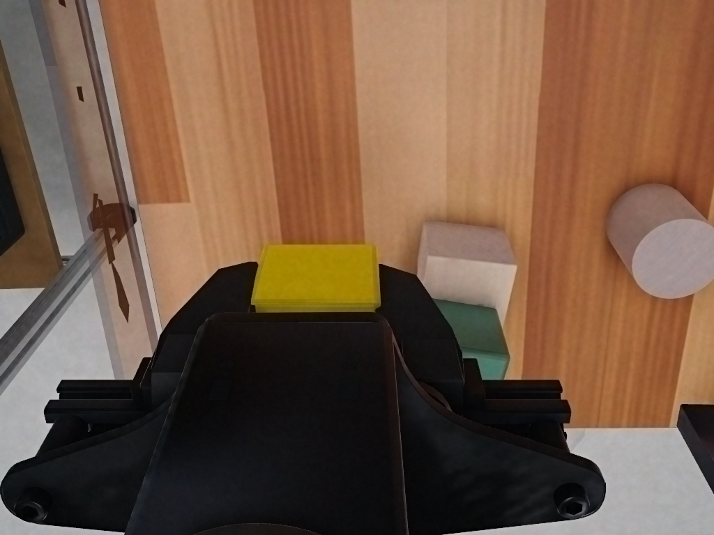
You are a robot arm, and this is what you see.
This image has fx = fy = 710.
| farther-by the wooden cylinder at <659, 229> vs pixel <376, 403> | 129mm |
| d(the wooden cylinder at <659, 229>, pixel <376, 403>) | 160mm |
| point-to-point distance pixel <185, 453>–pixel <161, 290> | 197mm |
| shallower of pixel <452, 49> and pixel <185, 453> | pixel <185, 453> |
| nearer of pixel <161, 290> and pixel <329, 85> | pixel <329, 85> |
| lens-to-pixel <316, 134> distance | 238mm |
| pixel <604, 66> range from camera | 224mm |
| direct distance pixel <329, 85>–pixel <316, 134> | 17mm |
